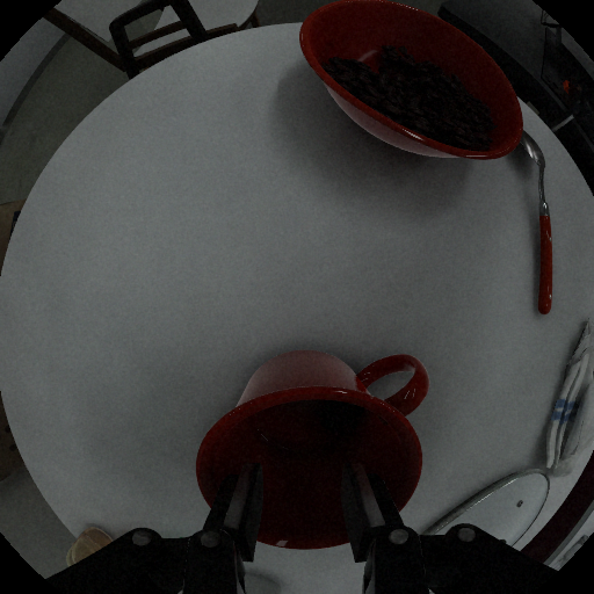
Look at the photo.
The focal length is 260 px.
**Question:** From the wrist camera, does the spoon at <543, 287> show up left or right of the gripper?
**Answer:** right

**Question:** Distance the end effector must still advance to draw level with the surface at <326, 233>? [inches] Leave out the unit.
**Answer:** 3.0

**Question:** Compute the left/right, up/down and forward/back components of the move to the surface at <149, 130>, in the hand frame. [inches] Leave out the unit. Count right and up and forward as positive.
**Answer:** -4.8, 8.1, 2.9

